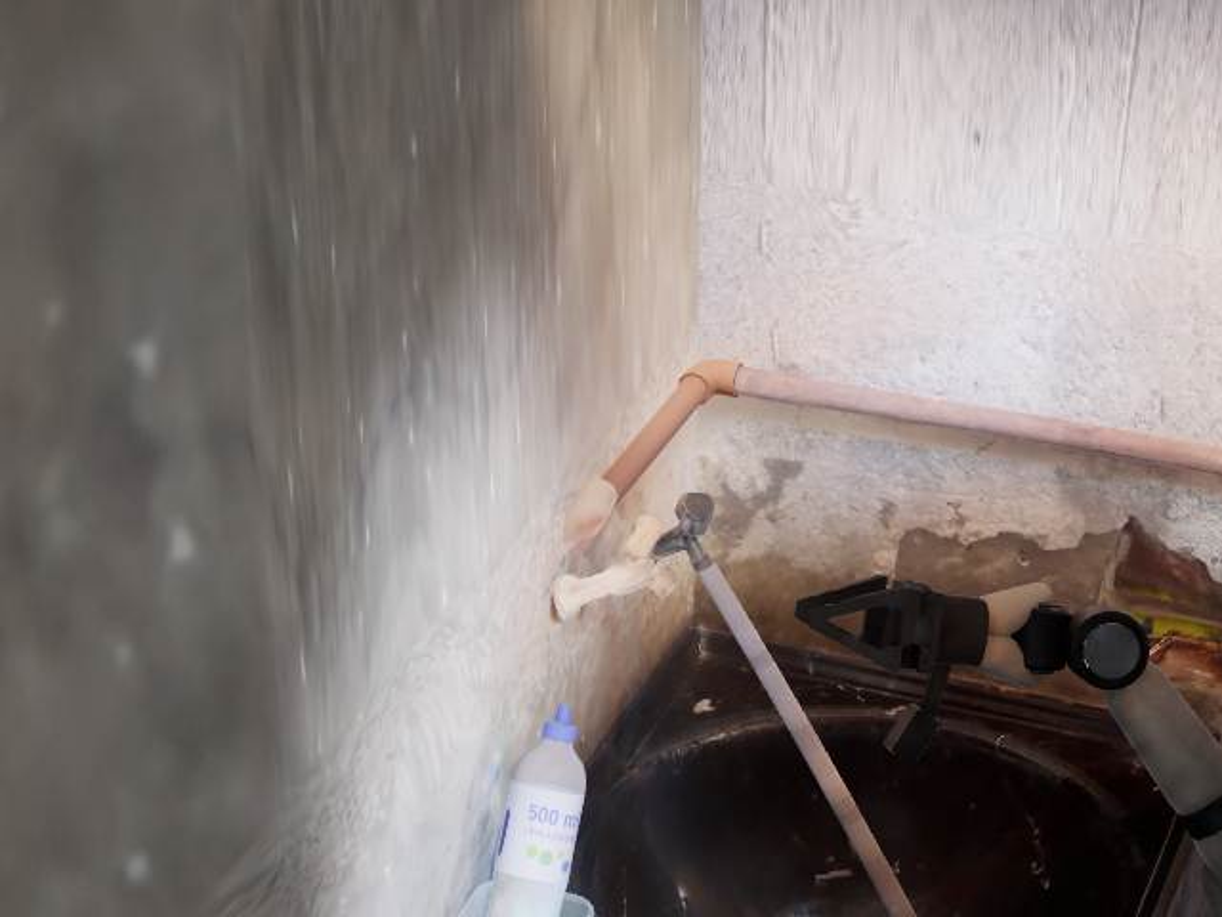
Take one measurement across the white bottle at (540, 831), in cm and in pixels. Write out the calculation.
Physical size ≈ 5.9 cm
Endpoints: (502, 824), (576, 838)
Size in pixels = √((576 - 502)² + (838 - 824)²) = 75 px
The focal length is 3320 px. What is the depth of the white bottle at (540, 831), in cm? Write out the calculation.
Distance from the camera = focal length · physical size / size in pixels = 3320 · 5.9 / 75 = 261.2 cm
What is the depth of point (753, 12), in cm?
280.1
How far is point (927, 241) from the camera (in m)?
2.85
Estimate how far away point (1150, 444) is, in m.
2.84
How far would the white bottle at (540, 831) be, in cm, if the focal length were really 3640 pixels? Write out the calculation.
Distance from the camera = focal length · physical size / size in pixels = 3640 · 5.9 / 75 = 286.3 cm
